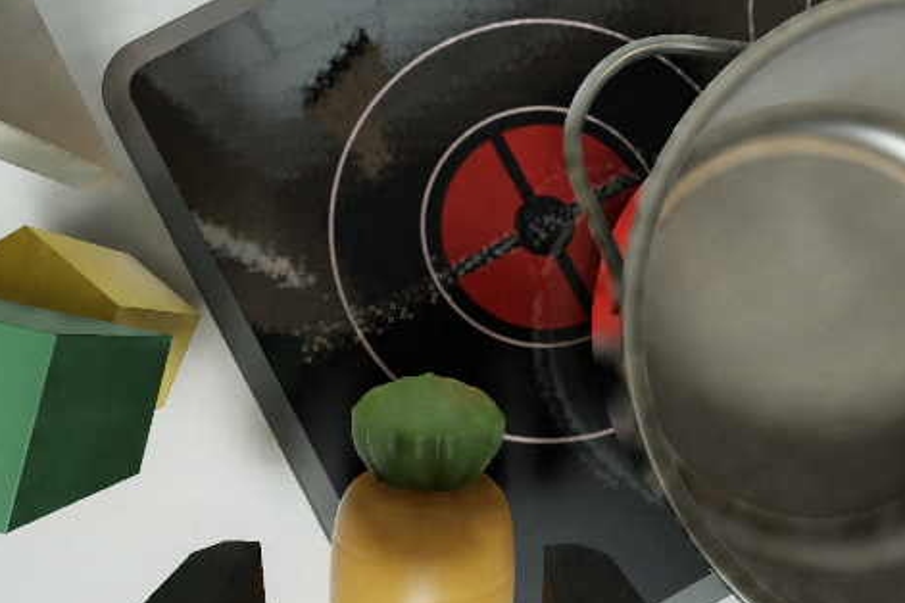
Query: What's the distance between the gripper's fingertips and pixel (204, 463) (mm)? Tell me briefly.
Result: Straight-line range from the fingertips to pixel (204, 463): 66 millimetres.
